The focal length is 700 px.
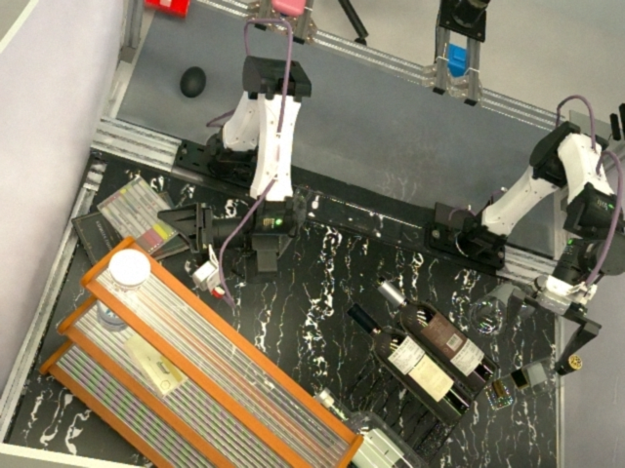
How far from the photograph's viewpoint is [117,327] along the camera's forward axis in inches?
46.08

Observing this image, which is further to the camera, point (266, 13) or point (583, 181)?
point (266, 13)

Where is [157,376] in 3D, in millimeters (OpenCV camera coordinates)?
(-254, 235, 1152)

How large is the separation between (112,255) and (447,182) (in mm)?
963

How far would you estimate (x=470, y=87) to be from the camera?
1925 millimetres

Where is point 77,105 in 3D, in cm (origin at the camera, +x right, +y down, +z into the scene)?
(-31.0, -16.9, 92.4)

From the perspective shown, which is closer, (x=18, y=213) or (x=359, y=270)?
(x=18, y=213)

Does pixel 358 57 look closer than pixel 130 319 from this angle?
No

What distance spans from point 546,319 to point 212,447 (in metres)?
0.91

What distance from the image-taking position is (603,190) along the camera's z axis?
1.18 meters

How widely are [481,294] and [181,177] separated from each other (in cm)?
74.9

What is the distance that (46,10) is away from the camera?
1.812 ft

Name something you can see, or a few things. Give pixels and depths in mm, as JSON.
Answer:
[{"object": "orange wooden shelf", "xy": [239, 381], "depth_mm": 1087}, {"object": "dark wine bottle", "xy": [445, 390], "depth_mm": 1314}]

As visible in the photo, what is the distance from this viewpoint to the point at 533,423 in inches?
61.09

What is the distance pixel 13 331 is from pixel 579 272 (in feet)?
3.02

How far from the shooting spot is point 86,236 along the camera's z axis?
1393 mm

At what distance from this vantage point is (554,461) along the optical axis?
1.53 m

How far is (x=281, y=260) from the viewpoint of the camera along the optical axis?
1529 millimetres
